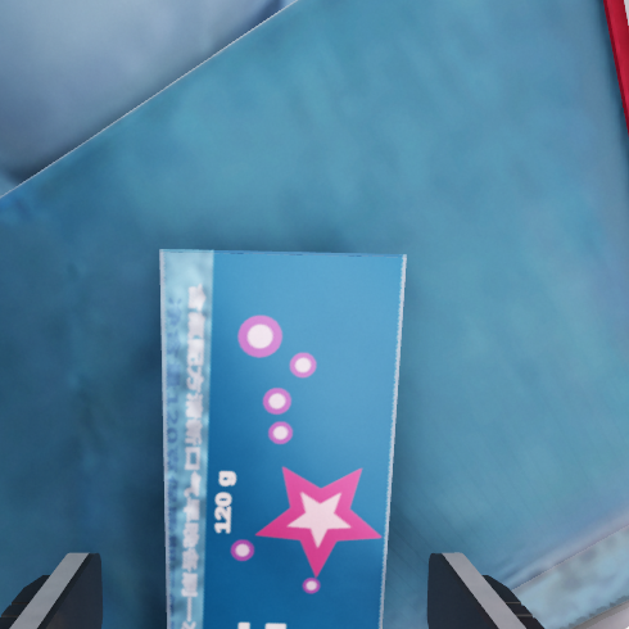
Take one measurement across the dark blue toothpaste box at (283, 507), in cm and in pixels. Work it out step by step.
Actual size ~ 4.9 cm
Opposite edges: (164, 507), (389, 507)
Size in the image = 389 - 164 = 225 px
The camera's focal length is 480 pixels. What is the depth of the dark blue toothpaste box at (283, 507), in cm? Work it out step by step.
Depth = focal length * actual size / size in the image = 480 * 4.9 / 225 = 10.5 cm
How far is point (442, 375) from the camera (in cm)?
13.8
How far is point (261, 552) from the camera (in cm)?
10.5
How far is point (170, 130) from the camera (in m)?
0.13
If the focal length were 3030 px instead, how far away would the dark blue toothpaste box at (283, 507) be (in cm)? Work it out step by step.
Depth = focal length * actual size / size in the image = 3030 * 4.9 / 225 = 66.0 cm
